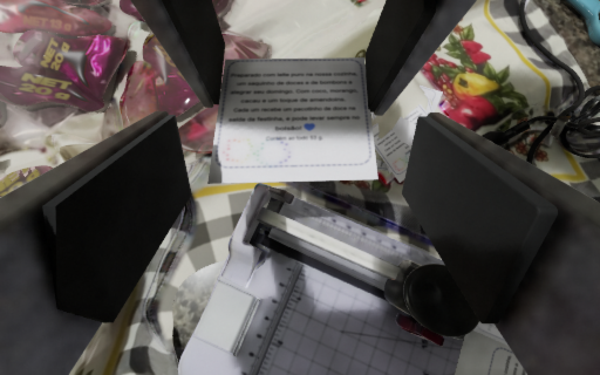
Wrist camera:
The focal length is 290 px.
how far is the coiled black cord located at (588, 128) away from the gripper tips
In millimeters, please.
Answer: around 299 millimeters
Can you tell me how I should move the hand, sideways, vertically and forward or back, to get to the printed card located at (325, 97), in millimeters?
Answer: right 11 millimeters / up 12 millimeters / forward 33 millimeters
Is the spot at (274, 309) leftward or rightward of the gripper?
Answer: left
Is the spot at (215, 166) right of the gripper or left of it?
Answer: left
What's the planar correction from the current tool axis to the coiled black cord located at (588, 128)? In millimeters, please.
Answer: right 253 millimeters / down 41 millimeters
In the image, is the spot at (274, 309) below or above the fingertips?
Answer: below
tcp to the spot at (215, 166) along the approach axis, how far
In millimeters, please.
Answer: around 8 millimeters
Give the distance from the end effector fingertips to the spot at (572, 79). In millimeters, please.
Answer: around 341 millimeters
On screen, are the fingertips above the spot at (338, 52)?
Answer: no
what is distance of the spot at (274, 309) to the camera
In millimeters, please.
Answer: around 169 millimeters
